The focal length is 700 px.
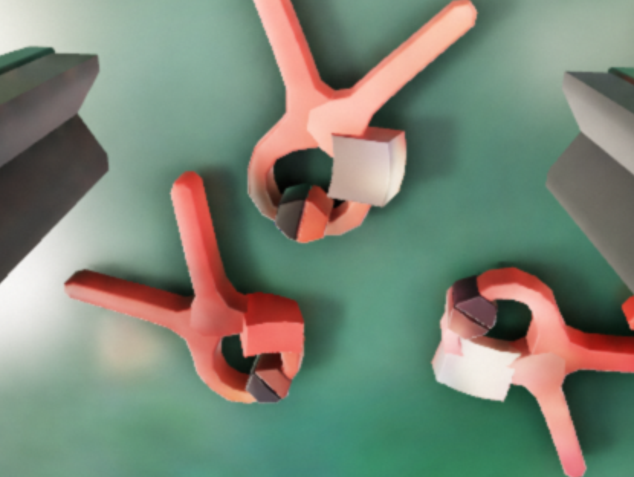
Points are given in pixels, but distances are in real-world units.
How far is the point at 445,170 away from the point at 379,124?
2.7 cm

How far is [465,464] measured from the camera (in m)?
0.290

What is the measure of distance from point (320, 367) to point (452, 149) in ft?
0.340

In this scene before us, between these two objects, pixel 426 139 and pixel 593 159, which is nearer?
pixel 593 159

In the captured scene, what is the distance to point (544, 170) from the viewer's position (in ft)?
0.755

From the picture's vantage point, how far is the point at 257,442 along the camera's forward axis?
0.988ft

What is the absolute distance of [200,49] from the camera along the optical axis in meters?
0.229

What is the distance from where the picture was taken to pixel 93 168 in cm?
11.6

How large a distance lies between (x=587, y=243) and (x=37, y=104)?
0.645 feet

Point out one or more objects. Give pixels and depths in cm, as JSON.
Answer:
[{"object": "red clamp", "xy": [202, 329], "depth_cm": 26.1}]

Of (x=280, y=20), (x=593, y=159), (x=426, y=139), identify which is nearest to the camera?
(x=593, y=159)

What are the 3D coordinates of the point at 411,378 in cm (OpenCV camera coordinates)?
(3.7, 5.5, 27.5)

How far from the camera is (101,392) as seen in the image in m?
0.301

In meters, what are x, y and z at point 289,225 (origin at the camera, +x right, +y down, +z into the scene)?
(-0.009, -0.004, 0.234)

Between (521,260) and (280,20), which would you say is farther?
(521,260)

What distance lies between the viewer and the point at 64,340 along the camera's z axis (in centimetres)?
29.1

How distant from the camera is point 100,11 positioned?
0.228 meters

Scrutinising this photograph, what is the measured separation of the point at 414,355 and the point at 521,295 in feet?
0.173
